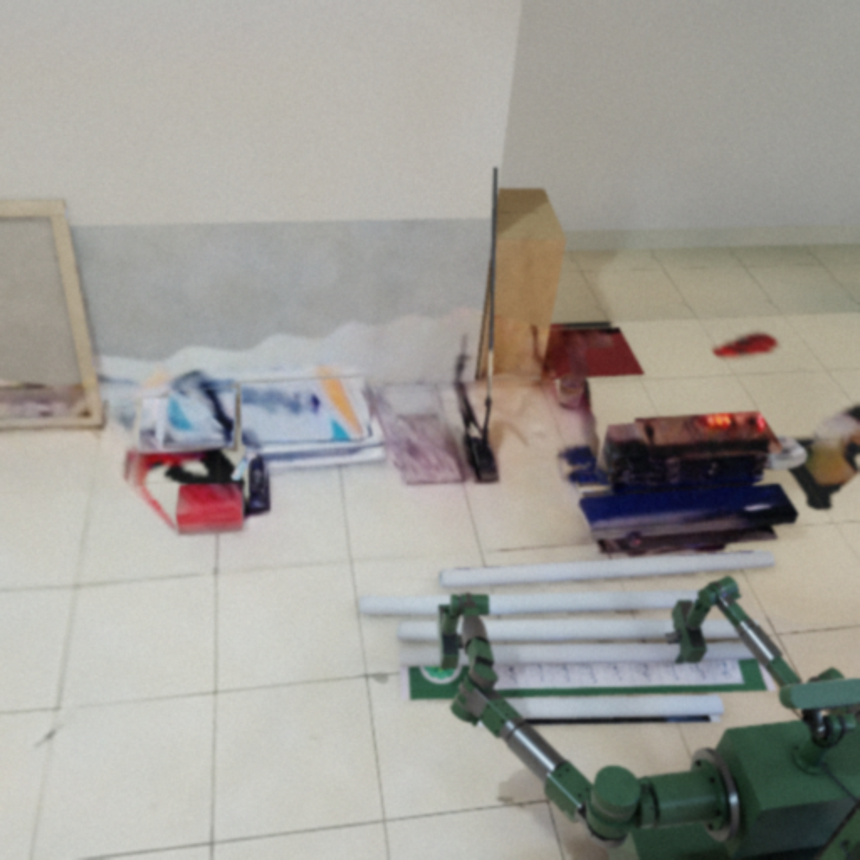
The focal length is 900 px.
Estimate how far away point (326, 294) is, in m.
3.115
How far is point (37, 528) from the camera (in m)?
2.783
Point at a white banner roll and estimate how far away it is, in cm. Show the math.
Pixel: (743, 561)
Edge pixels: (440, 579), (774, 558)
Apparent size = sqrt((774 - 440)^2 + (579 - 558)^2) = 335 px
Actual size: about 106.0 cm
Depth = focal length * actual size / apparent size = 900 * 106.0 / 335 = 284.8 cm
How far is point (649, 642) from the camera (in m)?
2.611
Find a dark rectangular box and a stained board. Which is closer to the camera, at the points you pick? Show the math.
Dark rectangular box: at (645, 464), depth: about 284.4 cm
Stained board: at (444, 456), depth: about 313.8 cm
Compare the depths: 284.4 < 313.8
Closer: dark rectangular box
